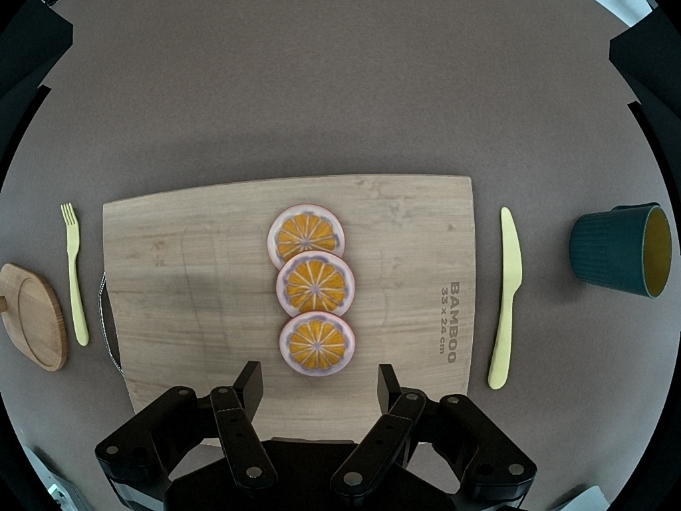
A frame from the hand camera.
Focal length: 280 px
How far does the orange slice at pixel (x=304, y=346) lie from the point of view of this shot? Roughly 195 millimetres from the viewpoint.
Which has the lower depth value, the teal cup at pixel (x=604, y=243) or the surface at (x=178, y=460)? The surface at (x=178, y=460) is closer to the camera.
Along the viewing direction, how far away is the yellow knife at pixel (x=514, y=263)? About 218 millimetres.
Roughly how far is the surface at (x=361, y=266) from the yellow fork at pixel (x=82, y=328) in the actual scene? approx 308 millimetres
